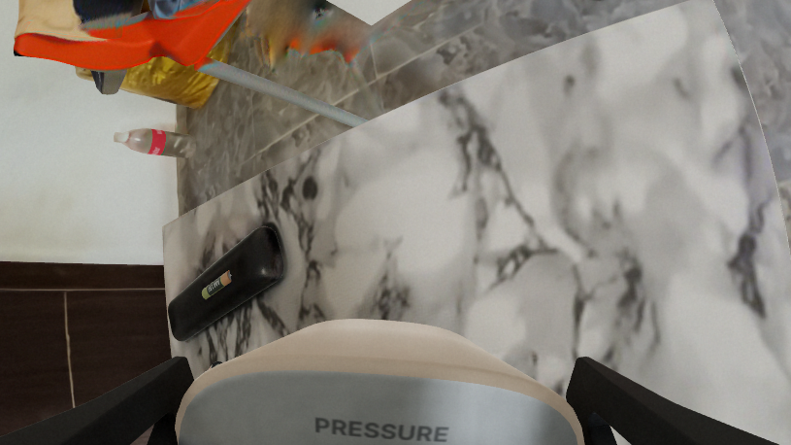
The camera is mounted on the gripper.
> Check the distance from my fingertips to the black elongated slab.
21.8 cm
